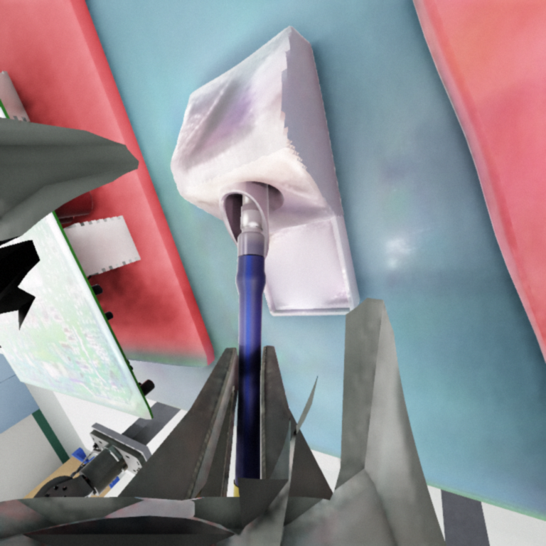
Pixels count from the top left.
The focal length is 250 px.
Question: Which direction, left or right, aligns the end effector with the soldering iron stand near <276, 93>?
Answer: Right.

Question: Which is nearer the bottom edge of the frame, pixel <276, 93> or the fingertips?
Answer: The fingertips.

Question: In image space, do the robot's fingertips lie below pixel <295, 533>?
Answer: No.

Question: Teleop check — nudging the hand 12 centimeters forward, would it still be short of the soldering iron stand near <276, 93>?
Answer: No.

